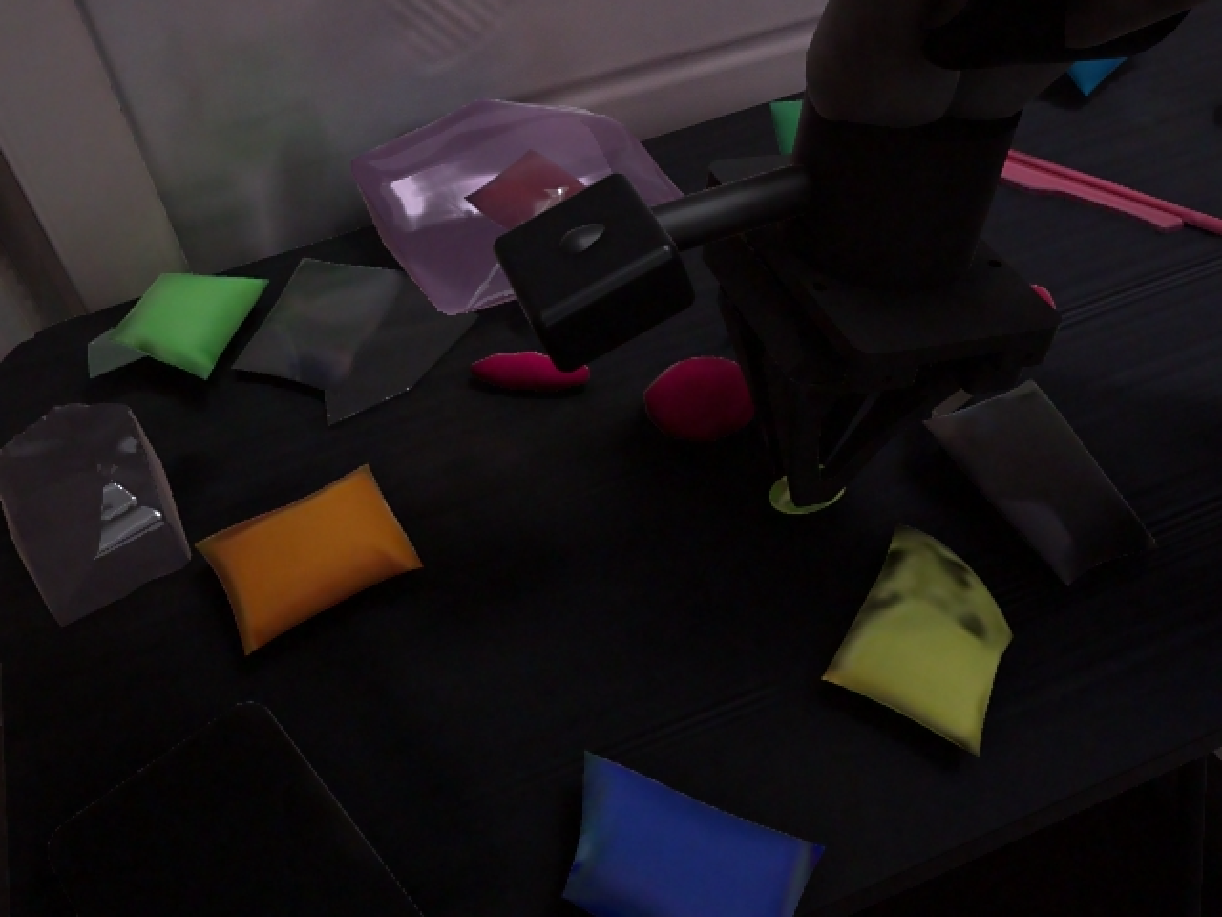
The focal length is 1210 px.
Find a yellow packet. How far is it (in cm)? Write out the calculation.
Location: (923, 640)
Opposite edges: (865, 603), (996, 666)
Size in the image = sqrt((996 - 865)**2 + (666 - 603)**2) = 145 px
Physical size ~ 4.4 cm
Distance = focal length * physical size / size in the image = 1210 * 4.4 / 145 = 36.7 cm
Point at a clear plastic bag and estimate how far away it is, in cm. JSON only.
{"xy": [107, 484], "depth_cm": 43.2}
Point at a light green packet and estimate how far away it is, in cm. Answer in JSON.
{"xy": [182, 302], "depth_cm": 50.8}
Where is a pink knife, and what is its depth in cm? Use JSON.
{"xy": [1058, 186], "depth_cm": 54.0}
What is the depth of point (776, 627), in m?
0.40
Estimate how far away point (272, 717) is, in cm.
38.5
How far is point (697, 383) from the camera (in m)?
0.45
